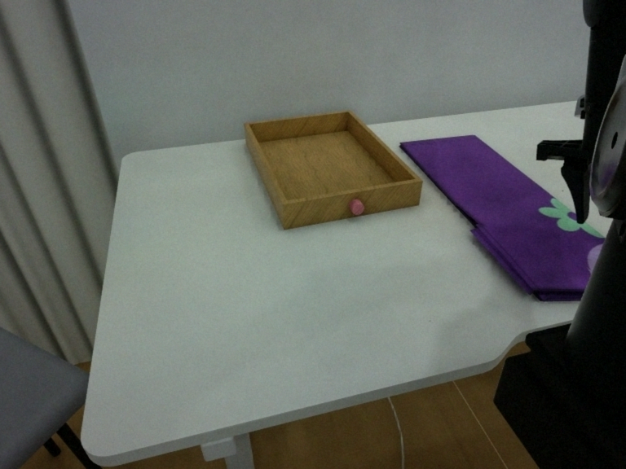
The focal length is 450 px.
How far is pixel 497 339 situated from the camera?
0.474 meters

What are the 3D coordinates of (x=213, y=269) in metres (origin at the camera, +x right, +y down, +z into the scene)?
(-0.124, 0.045, 0.566)

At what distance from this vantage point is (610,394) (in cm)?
20.7

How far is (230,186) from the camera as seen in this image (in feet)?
2.399

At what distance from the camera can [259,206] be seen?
68.4cm

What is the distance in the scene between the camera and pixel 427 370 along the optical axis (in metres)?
0.443

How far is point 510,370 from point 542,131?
77.8cm

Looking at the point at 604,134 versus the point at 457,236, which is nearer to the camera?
the point at 604,134

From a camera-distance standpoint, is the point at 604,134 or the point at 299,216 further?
the point at 299,216

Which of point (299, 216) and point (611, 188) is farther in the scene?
point (299, 216)

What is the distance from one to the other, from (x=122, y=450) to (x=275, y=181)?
0.395 m

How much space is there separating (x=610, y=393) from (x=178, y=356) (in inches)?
14.78

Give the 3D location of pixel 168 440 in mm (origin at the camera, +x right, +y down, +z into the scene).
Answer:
(-124, 177, 387)

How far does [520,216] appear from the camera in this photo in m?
0.631

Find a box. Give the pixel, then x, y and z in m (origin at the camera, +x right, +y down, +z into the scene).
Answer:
[309, 150], at (-0.007, -0.155, 0.827)

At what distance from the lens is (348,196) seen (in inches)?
24.91

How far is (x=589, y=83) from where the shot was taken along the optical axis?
452mm

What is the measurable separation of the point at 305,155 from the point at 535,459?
632 millimetres
